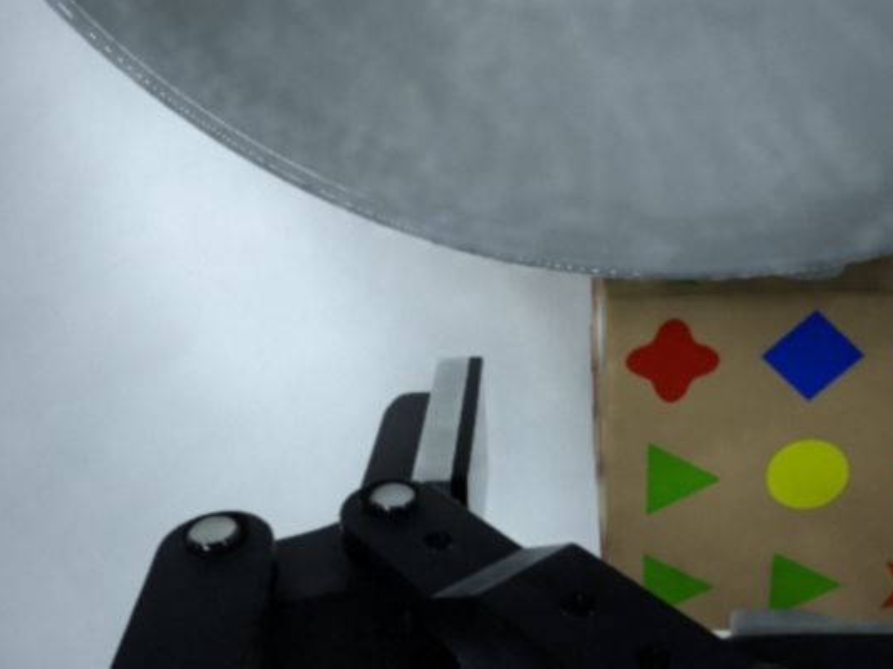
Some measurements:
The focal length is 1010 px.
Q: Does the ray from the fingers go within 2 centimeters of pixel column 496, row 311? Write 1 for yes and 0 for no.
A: 0
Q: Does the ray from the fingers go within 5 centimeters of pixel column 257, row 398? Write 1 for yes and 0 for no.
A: 0
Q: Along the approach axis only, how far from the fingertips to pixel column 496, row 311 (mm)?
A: 21 millimeters along the approach axis.
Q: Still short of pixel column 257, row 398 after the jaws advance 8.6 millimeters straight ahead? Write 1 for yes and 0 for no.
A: 1
